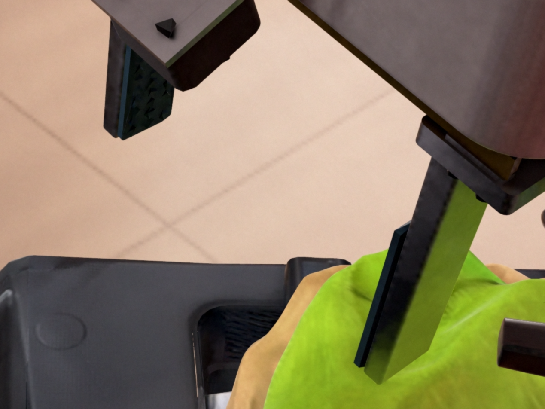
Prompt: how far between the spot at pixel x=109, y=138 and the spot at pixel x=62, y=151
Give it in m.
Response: 0.07

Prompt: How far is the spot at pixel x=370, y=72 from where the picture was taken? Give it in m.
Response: 2.24

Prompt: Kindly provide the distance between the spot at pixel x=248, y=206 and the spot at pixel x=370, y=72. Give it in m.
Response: 0.35

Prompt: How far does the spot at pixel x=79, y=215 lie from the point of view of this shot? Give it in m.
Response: 1.96

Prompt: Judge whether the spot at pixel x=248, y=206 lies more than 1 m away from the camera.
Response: yes

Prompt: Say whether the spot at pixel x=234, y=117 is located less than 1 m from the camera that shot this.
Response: no

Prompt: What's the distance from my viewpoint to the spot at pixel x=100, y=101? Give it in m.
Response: 2.13

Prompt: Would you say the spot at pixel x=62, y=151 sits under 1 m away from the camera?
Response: no

